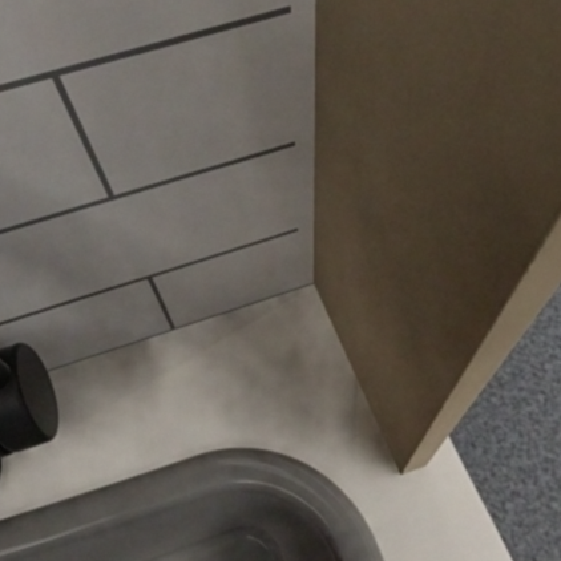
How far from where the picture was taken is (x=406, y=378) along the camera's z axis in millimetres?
138

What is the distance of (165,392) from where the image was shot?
7.58 inches

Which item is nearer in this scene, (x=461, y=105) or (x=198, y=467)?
(x=461, y=105)

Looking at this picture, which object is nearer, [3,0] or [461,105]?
[461,105]

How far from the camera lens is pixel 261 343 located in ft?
0.659

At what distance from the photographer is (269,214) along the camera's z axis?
0.171m

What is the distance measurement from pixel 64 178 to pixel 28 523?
0.107 m

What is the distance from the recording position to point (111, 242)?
156mm

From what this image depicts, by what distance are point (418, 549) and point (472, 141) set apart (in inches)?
5.15

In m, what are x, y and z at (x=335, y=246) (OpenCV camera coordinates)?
(0.016, -0.009, 0.165)

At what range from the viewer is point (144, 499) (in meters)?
0.169

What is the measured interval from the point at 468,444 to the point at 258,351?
2.301ft

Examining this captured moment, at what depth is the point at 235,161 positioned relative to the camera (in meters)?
0.148

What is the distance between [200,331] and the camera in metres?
0.205

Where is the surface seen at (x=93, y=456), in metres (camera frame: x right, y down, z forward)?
(-0.062, 0.059, 0.182)

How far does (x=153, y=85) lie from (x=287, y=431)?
114mm

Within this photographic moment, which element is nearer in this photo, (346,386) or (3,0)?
(3,0)
